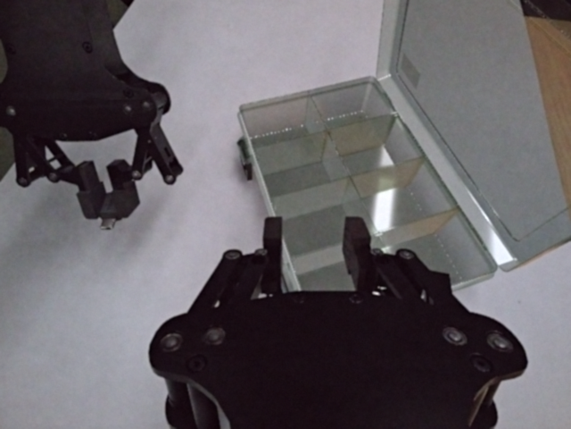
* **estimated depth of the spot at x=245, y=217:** 27 centimetres
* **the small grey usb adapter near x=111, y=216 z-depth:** 20 centimetres
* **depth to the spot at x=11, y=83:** 16 centimetres
